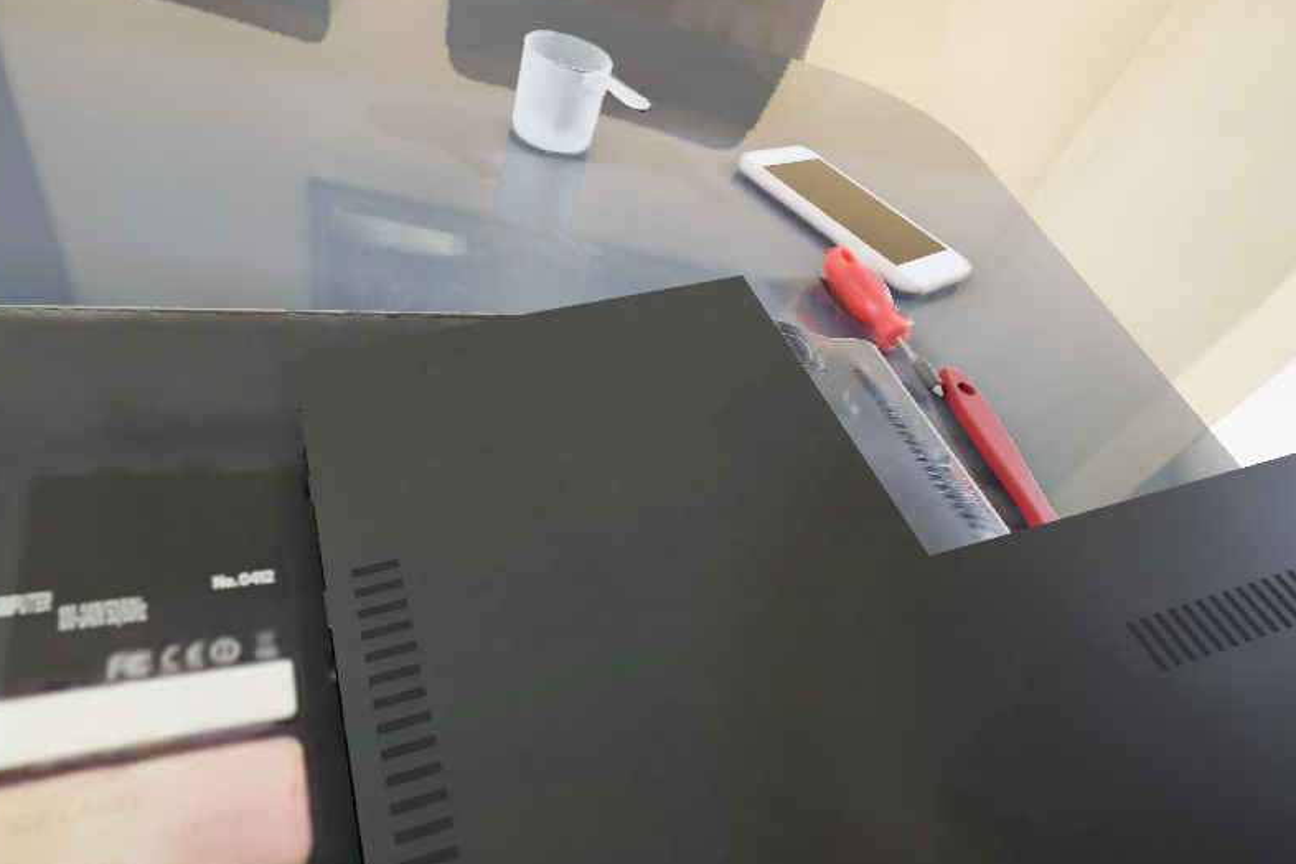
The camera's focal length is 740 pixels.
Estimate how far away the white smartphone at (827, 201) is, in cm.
46.9
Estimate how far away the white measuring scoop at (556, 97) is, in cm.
40.4
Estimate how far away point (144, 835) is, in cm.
12.8
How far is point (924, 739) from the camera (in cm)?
12.1
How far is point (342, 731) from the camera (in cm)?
14.8
